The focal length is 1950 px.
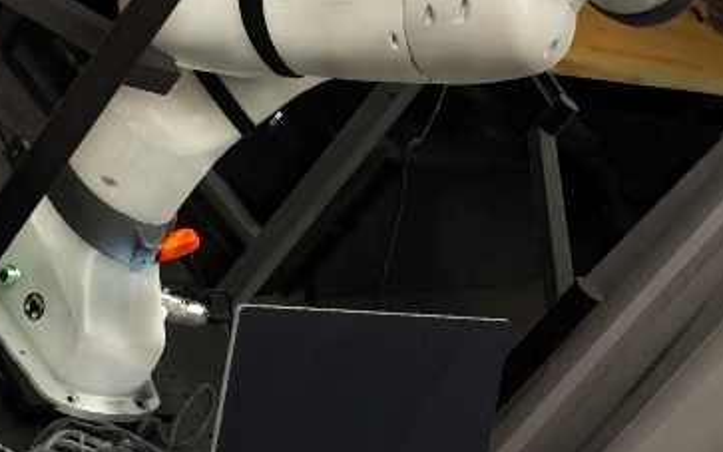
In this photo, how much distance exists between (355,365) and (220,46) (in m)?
0.286

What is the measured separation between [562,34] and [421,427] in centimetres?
32.0

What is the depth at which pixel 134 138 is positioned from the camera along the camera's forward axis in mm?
1620

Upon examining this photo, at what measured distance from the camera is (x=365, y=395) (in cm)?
143.8

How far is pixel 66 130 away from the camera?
132.0 cm

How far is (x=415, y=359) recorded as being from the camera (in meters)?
1.481

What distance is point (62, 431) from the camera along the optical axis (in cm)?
161.9

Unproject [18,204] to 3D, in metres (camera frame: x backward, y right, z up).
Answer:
(-1.344, -0.234, 0.015)

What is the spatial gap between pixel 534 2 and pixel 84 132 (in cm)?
34.5

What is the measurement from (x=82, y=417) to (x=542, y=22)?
52.4 centimetres

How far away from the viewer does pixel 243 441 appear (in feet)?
4.380

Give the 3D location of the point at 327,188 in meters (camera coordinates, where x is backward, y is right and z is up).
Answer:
(-3.714, -0.064, 0.072)

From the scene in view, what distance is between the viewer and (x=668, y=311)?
3.349 m

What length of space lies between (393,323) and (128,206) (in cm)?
30.7

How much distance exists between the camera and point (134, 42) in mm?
1293

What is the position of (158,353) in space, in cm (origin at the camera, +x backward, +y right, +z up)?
(-169.2, -17.5, -11.0)

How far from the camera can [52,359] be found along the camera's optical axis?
64.69 inches
